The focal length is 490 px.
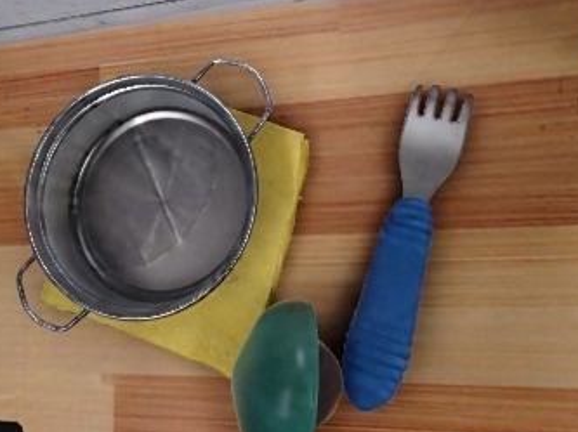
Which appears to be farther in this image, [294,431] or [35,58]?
[35,58]

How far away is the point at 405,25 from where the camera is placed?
0.221 m

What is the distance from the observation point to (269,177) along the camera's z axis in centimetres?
21.2

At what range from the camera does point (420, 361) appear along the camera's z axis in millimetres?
205

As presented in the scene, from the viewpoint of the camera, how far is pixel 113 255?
216 millimetres

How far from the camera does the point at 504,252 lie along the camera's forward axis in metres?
0.206

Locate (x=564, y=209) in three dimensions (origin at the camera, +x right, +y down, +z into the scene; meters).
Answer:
(0.107, -0.003, 0.205)

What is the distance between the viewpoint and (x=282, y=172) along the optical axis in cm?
21.0

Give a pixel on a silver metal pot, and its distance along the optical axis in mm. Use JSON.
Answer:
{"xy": [118, 212], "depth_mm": 218}

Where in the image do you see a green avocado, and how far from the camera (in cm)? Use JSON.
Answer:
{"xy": [280, 412], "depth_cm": 15.8}

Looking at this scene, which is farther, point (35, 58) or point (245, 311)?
point (35, 58)

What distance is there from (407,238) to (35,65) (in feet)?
0.675

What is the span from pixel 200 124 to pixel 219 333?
0.305 ft

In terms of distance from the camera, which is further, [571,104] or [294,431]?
[571,104]

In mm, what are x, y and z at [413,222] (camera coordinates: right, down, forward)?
(49, 2, 202)

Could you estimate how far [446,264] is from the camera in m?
0.208

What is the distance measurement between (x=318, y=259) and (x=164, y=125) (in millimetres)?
93

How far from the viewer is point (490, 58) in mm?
215

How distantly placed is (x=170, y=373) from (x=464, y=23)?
20.1 cm
